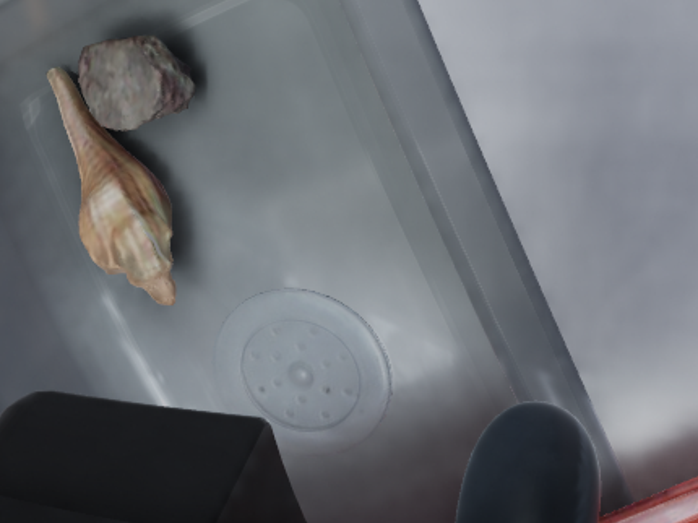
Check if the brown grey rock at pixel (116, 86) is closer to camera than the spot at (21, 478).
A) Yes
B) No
B
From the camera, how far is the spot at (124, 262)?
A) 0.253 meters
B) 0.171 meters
A
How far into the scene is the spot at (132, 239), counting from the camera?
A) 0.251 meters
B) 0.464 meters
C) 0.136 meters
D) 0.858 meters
A
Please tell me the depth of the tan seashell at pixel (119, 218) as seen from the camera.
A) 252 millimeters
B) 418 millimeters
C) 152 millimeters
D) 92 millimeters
A
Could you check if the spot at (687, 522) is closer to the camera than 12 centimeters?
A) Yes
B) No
B
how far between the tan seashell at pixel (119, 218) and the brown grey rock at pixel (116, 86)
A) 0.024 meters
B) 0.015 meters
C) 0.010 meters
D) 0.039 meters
D
